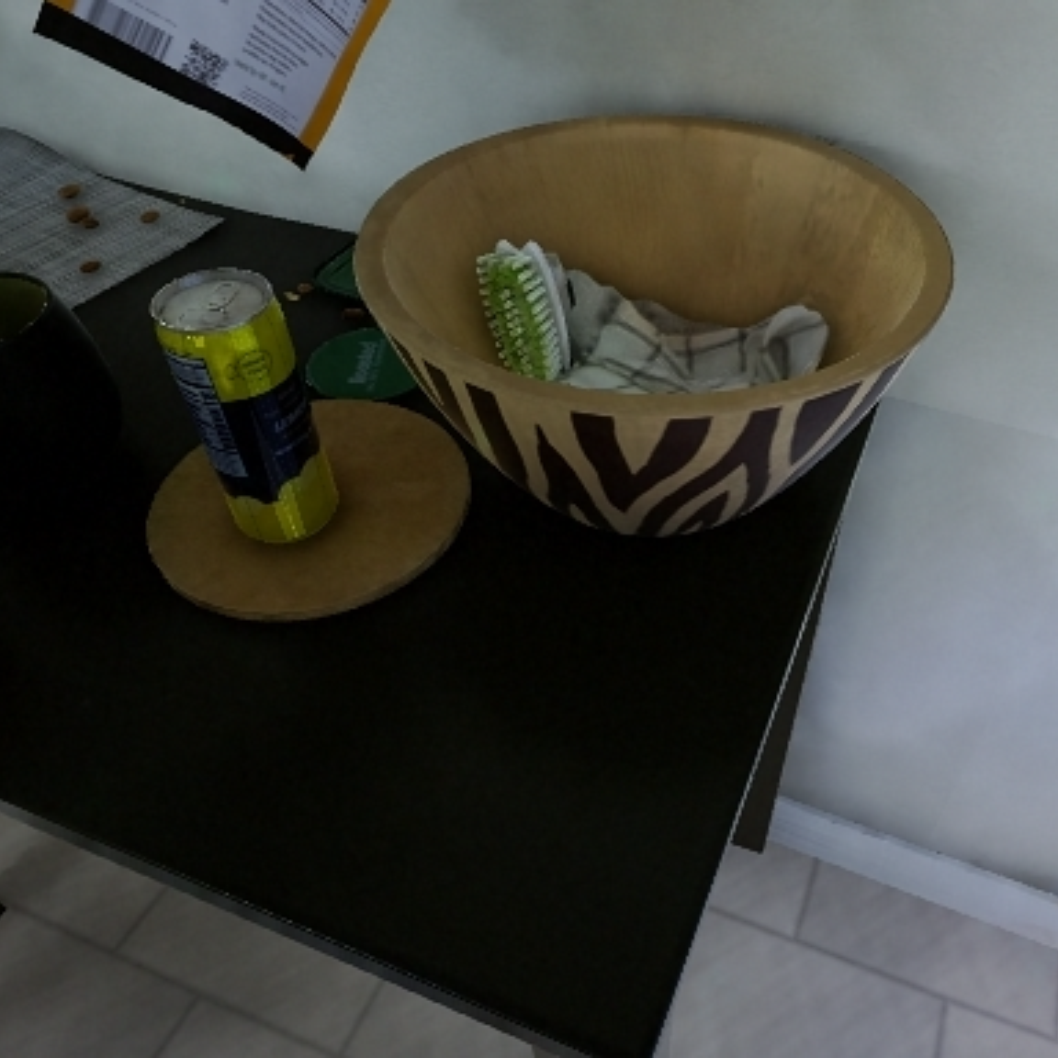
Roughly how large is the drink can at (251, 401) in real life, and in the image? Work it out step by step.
True span ~ 14.7 cm
Edges: (198, 272), (308, 536)
Span in the image = sqrt((308 - 198)**2 + (536 - 272)**2) = 286 px
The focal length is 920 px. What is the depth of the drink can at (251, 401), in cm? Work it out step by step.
Depth = focal length * true span / span in the image = 920 * 14.7 / 286 = 47.3 cm
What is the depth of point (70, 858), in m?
1.155
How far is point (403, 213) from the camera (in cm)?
50.8
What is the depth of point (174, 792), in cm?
42.2
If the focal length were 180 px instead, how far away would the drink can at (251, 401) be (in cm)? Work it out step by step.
Depth = focal length * true span / span in the image = 180 * 14.7 / 286 = 9.3 cm
